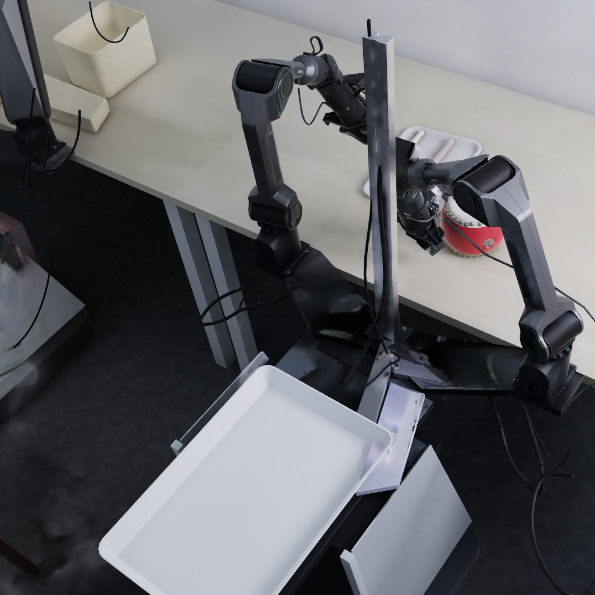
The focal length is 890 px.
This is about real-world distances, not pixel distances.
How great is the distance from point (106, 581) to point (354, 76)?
140.9cm

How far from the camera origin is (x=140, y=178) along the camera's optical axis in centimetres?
216.7

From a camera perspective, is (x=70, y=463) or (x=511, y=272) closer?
(x=511, y=272)

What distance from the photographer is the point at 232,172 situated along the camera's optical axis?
213.6 centimetres

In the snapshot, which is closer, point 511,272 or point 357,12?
point 511,272

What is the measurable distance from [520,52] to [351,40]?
509mm

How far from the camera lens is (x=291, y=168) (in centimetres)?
212.0

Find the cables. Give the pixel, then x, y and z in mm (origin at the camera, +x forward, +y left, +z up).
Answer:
[504, 443], at (1579, -366, -258)

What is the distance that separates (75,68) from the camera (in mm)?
2398

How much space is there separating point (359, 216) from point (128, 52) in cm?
85.4

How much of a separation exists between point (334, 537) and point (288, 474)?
13.9cm

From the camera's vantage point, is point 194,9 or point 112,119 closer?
point 112,119

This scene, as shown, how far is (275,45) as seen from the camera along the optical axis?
246.6 centimetres

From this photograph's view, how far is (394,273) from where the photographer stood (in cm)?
156.0

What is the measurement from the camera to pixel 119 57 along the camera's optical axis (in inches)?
93.09

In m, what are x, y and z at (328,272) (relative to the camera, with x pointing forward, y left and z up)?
(1.846, -0.063, 0.051)

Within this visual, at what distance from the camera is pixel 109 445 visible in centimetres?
257.1

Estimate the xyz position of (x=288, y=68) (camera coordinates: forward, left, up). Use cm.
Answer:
(159.1, 1.6, 40.9)
